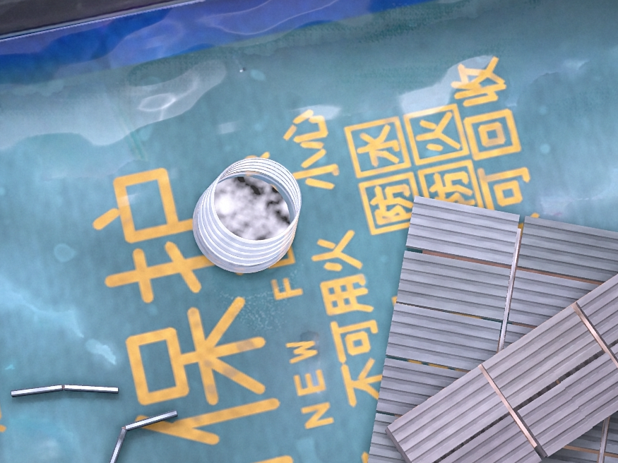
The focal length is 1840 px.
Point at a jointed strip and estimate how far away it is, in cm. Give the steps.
Location: (50, 387)
Edges: (10, 391), (118, 387)
Size in pixels = sqrt((118 - 10)^2 + (391 - 387)^2) = 108 px
Physical size: about 9.1 cm
Depth = focal length * physical size / size in pixels = 1840 * 9.1 / 108 = 155.0 cm
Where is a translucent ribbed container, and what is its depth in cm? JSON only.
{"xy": [234, 223], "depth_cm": 160.0}
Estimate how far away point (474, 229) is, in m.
1.615
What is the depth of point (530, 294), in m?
1.603
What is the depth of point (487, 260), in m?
1.609
